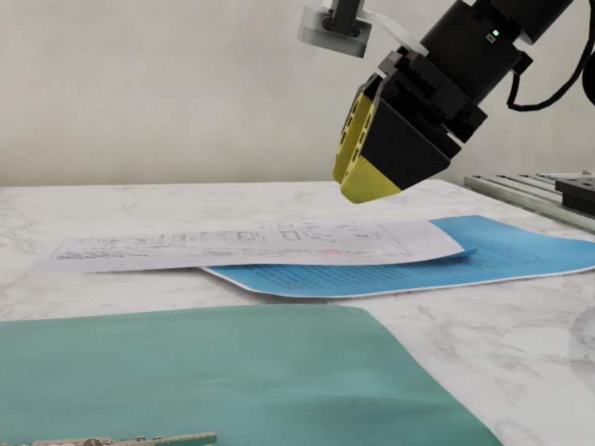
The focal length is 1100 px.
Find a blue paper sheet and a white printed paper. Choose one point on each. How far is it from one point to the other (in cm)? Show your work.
Blue paper sheet: pixel (502, 242), depth ≈ 81.9 cm
White printed paper: pixel (236, 249), depth ≈ 78.6 cm
Gap in the image plane ≈ 19.5 cm
Depth gap = 81.9 − 78.6 = 3.3 cm
Distance = √(gap in the image plane² + depth gap²) = √(19.5² + 3.3²) = 19.8 cm
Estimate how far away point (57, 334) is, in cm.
55.6
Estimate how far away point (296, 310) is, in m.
0.60
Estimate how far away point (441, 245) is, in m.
0.80
